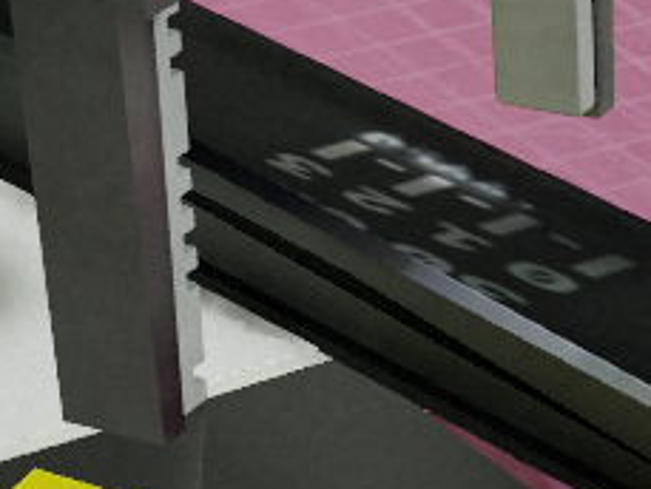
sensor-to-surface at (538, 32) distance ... 0.477 m
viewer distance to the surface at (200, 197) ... 0.539 m
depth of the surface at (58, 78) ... 0.403 m
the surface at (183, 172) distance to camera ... 0.410 m
